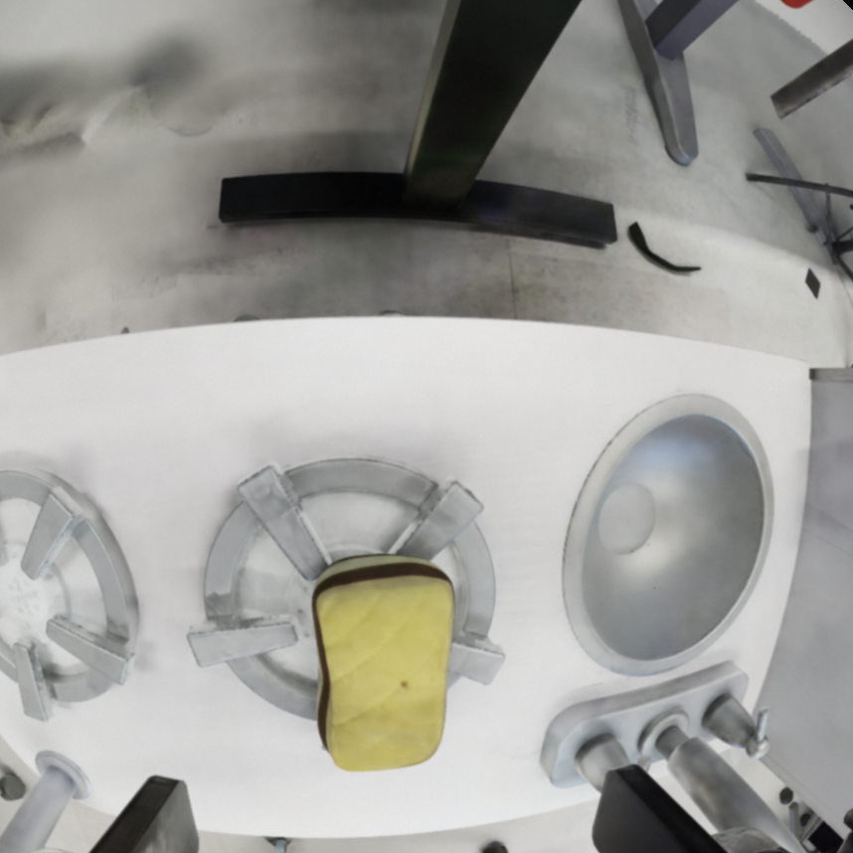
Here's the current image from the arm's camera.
Input: How deep is the sink bowl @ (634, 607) relative to the fingertips, in the gripper's pointing direction, in centimeters?
Output: 17.6
Input: What's the spacing between the jaw tips and the tap knob @ (724, 711), in centimeters?
Output: 25.9
Input: Compute the up-down displacement of the tap spout from the gripper's pointing axis in the tool frame. (Unit: centimeters) Count down as positive.
Output: +4.1
Input: What is the yellow sponge cake slice's position relative to the fingertips, in the tool frame, in centimeters? Count right and down and forward as positive.
Output: [+0.4, -0.9, +5.4]
